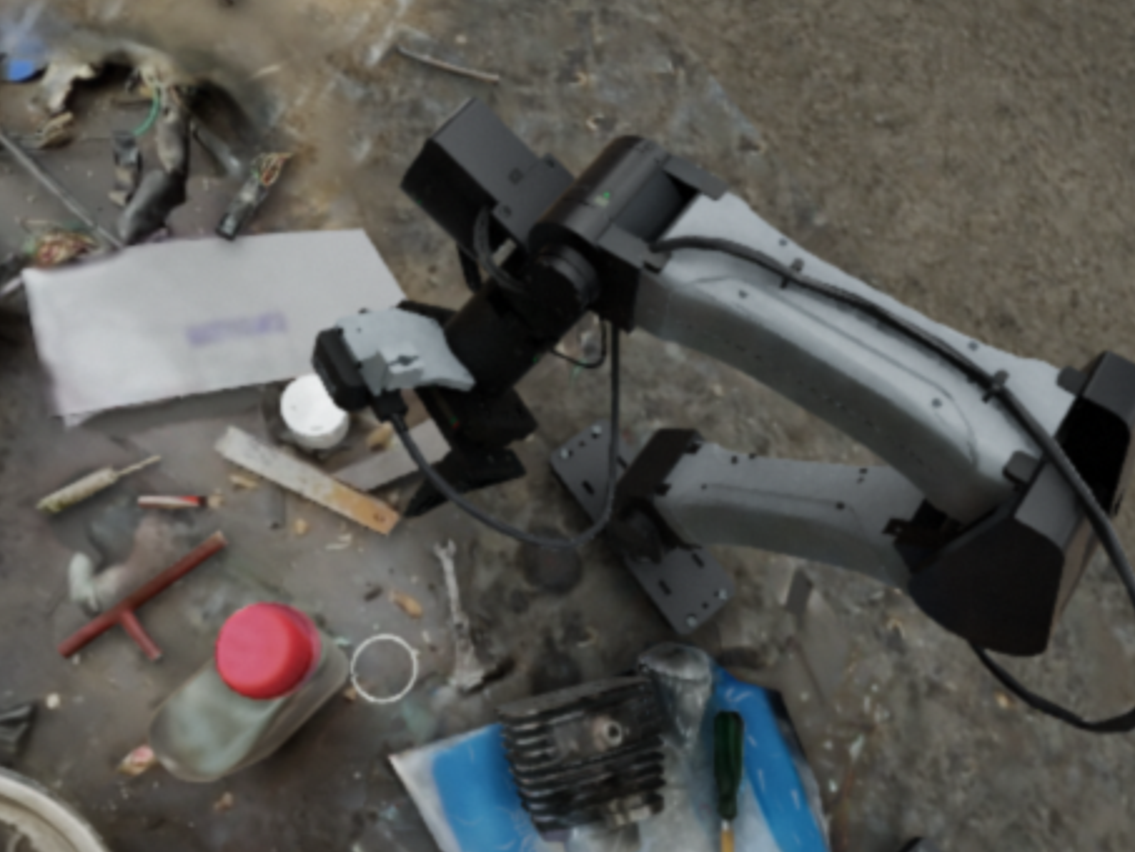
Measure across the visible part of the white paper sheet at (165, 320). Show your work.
Real size: about 31.6 cm
Endpoints: (35, 341), (397, 283)
Apparent size = sqrt((397 - 35)^2 + (341 - 283)^2) = 367 px
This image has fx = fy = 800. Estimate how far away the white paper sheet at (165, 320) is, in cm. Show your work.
Distance = focal length * real size / apparent size = 800 * 31.6 / 367 = 68.9 cm
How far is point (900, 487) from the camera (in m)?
0.428
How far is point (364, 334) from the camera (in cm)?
44.4
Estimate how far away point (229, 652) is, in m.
0.416
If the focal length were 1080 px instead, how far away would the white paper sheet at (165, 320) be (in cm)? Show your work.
Distance = focal length * real size / apparent size = 1080 * 31.6 / 367 = 93.0 cm
